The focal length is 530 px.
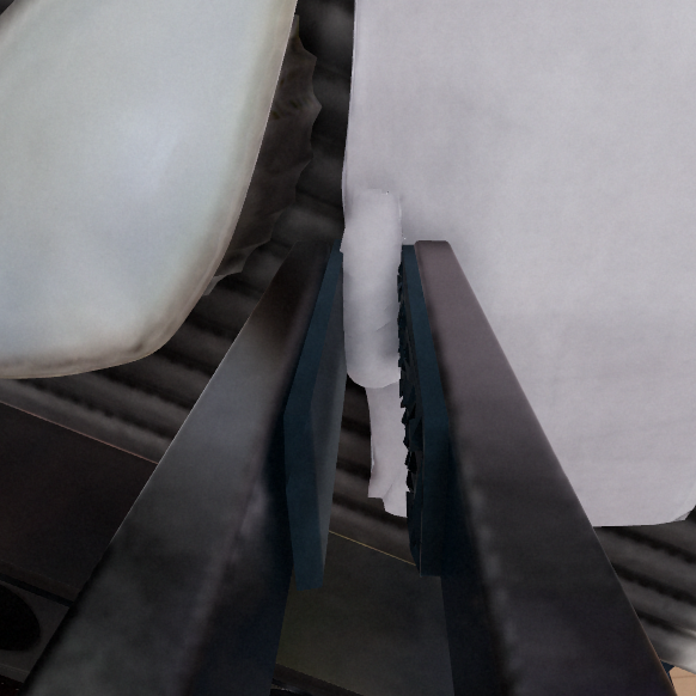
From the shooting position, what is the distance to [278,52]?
0.064 meters

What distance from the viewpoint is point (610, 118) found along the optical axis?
2.99 inches

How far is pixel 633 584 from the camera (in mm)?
121

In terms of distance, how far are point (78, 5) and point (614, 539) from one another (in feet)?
0.444

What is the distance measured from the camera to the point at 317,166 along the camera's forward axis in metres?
0.092

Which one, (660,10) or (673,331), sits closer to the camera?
(660,10)

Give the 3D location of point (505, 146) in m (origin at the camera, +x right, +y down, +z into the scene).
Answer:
(0.025, -0.032, 0.080)

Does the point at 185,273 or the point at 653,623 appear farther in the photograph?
the point at 653,623

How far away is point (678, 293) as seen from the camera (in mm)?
87

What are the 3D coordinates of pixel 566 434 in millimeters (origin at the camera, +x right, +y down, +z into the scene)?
(44, 17, 103)

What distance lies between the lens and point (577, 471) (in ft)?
0.352

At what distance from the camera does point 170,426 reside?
126 mm

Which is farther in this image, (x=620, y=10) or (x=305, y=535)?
(x=620, y=10)

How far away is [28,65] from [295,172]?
3.8 centimetres

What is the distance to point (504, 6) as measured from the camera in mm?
73

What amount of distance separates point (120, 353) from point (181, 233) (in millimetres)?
21

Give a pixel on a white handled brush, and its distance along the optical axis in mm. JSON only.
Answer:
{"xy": [150, 153], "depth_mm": 68}
